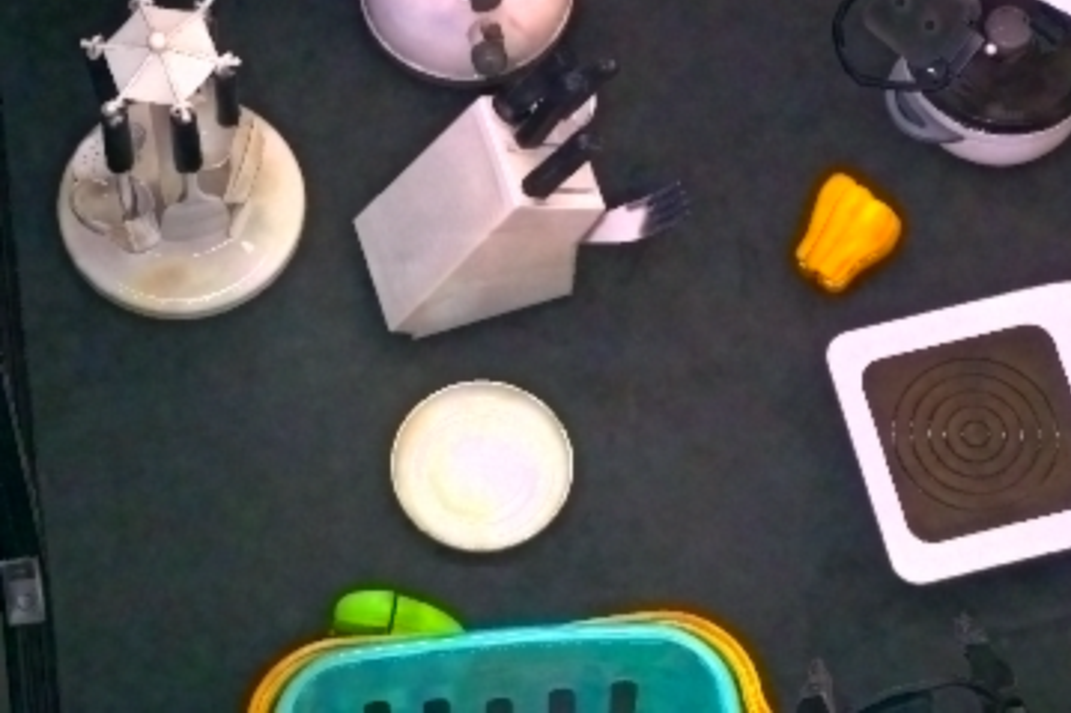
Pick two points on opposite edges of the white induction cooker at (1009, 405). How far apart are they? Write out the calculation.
Physical size ≈ 15.7 cm
Edges: (982, 298), (1048, 560)
Size in the image = sqrt((1048 - 982)^2 + (560 - 298)^2) = 270 px
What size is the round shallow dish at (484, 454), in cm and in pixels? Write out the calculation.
Physical size ≈ 9.9 cm
Edges: (391, 466), (572, 466)
Size in the image = 572 - 391 = 181 px
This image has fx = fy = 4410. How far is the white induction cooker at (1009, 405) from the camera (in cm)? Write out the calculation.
Distance = focal length * physical size / size in the image = 4410 * 15.7 / 270 = 256.4 cm
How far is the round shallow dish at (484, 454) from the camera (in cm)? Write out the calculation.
Distance = focal length * physical size / size in the image = 4410 * 9.9 / 181 = 241.2 cm
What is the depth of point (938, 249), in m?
2.518
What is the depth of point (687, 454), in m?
2.448
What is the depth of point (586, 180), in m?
2.407
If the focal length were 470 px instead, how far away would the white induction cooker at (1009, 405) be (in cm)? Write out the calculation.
Distance = focal length * physical size / size in the image = 470 * 15.7 / 270 = 27.3 cm
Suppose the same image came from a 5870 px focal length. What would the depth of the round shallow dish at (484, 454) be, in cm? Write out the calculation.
Distance = focal length * physical size / size in the image = 5870 * 9.9 / 181 = 321.1 cm
